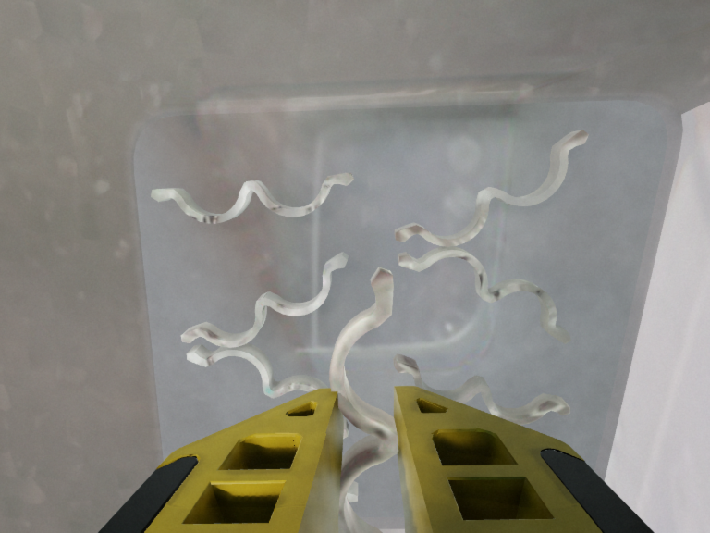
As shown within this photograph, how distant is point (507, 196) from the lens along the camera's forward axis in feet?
0.479

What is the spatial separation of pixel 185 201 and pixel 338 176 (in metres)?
0.060

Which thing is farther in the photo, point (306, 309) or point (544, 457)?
point (306, 309)

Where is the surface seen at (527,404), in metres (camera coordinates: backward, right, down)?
(-0.175, 0.077, 0.061)

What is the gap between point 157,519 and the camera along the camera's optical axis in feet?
0.165

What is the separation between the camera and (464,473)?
0.057 meters

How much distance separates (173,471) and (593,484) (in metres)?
0.061

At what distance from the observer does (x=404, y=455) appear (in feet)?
0.247

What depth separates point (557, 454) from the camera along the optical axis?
0.060 m

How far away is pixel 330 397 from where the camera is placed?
0.273ft

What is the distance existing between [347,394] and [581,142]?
12.3cm

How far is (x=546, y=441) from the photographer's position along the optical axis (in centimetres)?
6.4

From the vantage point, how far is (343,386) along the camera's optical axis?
8.6 cm

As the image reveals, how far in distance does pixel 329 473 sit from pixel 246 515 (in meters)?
0.016

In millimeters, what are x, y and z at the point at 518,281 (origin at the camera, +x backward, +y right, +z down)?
(-157, 65, 6)

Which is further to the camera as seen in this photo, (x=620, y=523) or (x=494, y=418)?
(x=494, y=418)

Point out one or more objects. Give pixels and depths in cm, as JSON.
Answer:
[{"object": "wavy white strip", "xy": [376, 447], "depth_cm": 8.9}]
